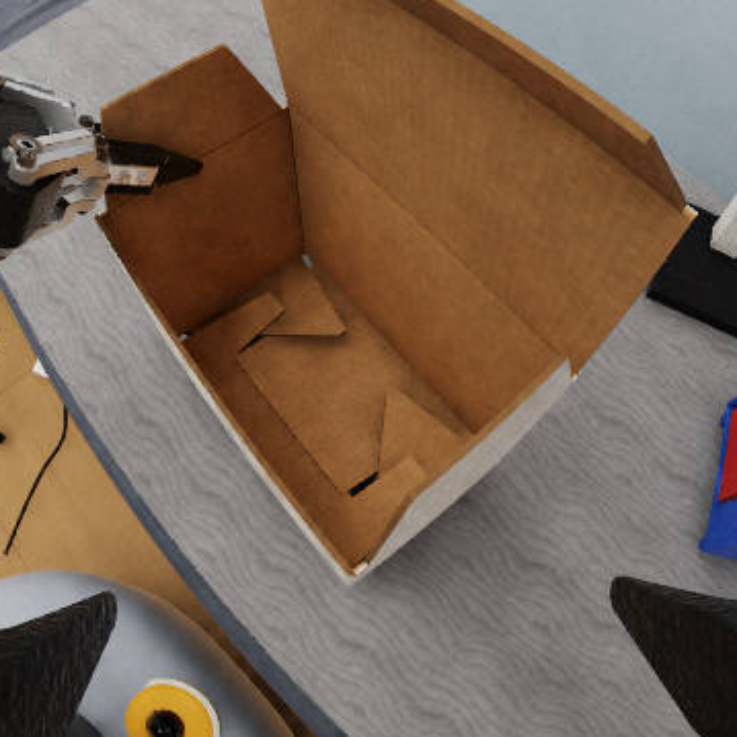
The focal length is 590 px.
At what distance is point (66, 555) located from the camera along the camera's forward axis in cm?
86.6

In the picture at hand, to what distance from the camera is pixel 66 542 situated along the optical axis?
0.873m

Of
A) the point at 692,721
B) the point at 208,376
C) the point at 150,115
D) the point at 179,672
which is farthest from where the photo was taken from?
the point at 179,672

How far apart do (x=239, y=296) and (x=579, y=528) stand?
26.9 centimetres

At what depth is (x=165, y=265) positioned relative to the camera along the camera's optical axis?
313 mm

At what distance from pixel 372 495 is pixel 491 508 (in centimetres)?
7.8

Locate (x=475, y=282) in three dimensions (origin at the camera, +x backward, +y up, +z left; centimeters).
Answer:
(-24.6, 3.5, -4.5)

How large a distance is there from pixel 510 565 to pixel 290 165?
0.271m

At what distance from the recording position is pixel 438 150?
0.194m

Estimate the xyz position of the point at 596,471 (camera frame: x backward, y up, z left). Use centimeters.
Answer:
(-36.6, -7.1, -14.7)

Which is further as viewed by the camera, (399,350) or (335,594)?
(399,350)

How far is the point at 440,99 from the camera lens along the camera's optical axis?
0.170 m

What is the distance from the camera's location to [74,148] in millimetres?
184

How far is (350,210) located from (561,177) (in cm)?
16.8

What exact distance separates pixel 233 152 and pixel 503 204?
0.158 metres

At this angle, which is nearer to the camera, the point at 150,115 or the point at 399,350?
the point at 150,115

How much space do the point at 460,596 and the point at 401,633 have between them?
41mm

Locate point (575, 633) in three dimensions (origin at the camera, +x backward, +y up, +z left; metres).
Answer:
(-0.328, -0.166, -0.126)

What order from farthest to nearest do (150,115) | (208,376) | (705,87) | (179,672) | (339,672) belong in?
(179,672)
(705,87)
(208,376)
(339,672)
(150,115)

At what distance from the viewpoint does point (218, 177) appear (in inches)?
11.29

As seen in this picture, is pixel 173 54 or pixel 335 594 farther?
pixel 173 54

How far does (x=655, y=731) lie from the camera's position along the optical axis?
301mm

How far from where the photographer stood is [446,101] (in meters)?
0.168
